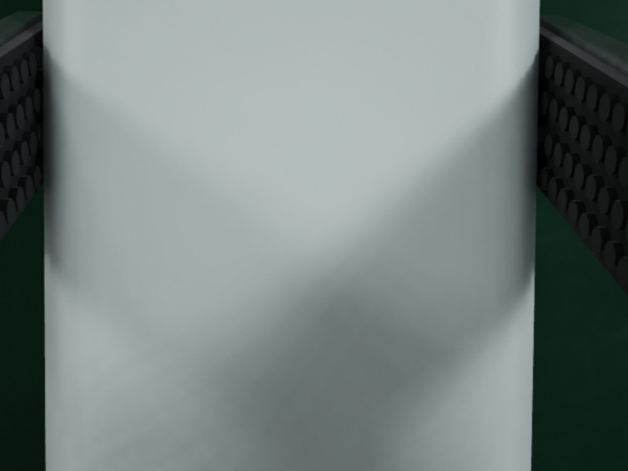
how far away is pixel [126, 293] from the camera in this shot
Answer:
Roughly 4 inches.
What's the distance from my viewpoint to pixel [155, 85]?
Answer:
Roughly 4 inches.
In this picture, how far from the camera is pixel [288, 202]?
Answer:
Roughly 4 inches.
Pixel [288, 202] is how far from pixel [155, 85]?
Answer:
Roughly 1 inch.
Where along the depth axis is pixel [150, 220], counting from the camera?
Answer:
Roughly 4 inches.
